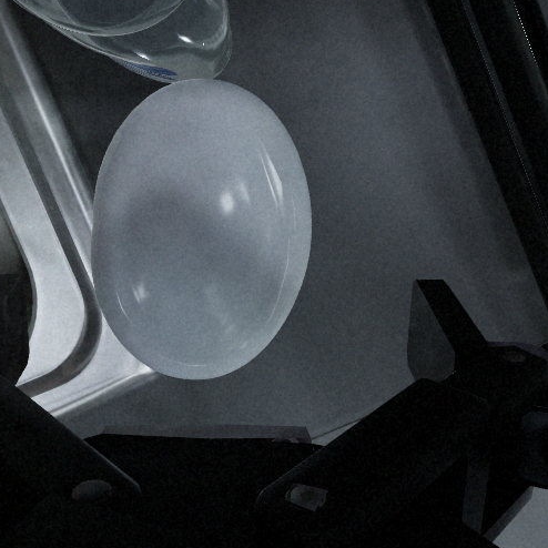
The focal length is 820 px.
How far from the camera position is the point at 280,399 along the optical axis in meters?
0.412

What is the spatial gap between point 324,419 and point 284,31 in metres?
0.192

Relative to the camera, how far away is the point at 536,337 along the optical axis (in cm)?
41.4

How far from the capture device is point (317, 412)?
41.4cm

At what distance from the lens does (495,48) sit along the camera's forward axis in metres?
0.339

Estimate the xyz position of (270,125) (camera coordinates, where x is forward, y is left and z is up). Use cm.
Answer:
(17.9, 0.1, 3.3)

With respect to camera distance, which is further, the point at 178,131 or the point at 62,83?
the point at 62,83

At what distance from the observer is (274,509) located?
9.6 centimetres

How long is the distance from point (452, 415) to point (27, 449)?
0.057 meters

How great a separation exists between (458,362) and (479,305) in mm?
270

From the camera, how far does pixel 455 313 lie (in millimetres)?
164

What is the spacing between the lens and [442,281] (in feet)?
0.590

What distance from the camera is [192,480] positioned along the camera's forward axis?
0.111 m

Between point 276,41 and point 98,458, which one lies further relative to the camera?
point 276,41

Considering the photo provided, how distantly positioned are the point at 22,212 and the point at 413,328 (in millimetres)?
257

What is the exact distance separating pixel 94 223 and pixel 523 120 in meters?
0.225

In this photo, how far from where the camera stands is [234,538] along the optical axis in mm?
99

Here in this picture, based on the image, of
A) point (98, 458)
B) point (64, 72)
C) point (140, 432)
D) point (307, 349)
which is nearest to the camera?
point (98, 458)

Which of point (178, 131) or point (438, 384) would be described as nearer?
point (438, 384)

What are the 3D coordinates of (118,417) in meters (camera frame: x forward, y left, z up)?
(0.409, 0.078, -0.071)

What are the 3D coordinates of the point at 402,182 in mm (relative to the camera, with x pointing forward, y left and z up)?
(398, -62, 45)

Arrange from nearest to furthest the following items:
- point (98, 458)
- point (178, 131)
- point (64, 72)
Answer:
point (98, 458) < point (178, 131) < point (64, 72)

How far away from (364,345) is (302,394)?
3.9 centimetres
